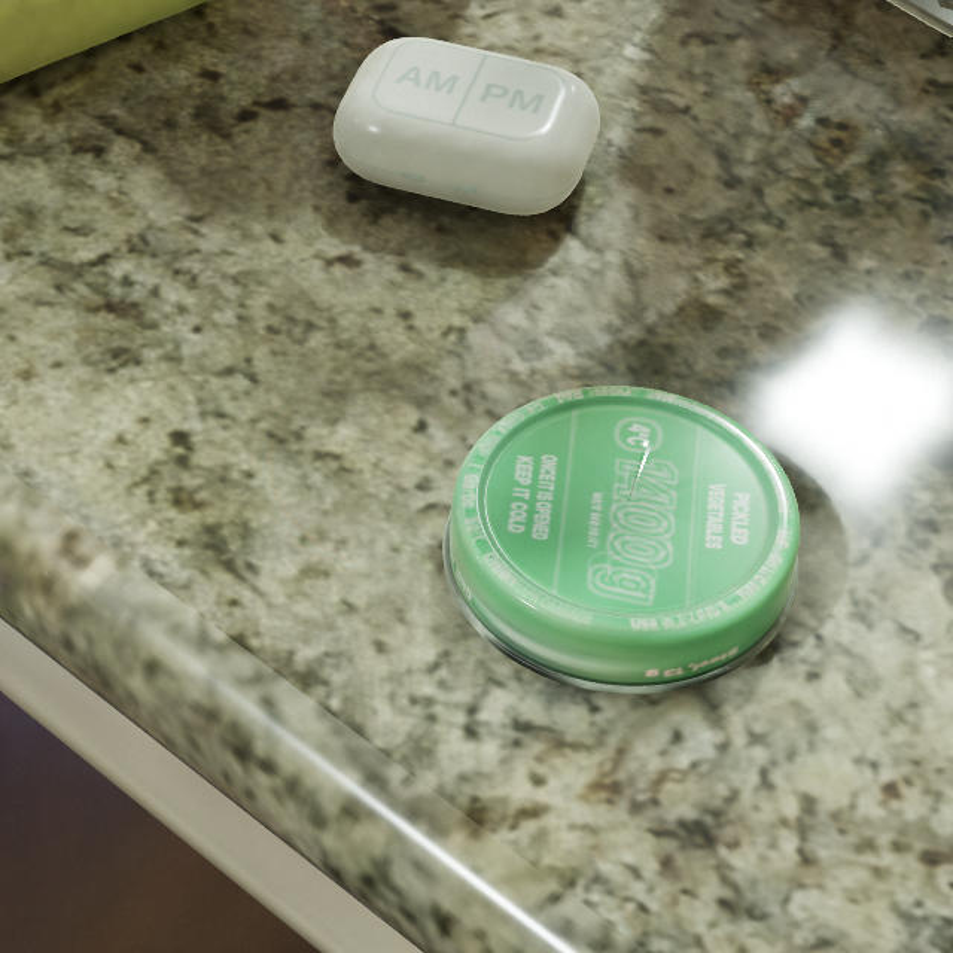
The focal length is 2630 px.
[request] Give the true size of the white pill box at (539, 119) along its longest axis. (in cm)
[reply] 5.9 cm, roughly.
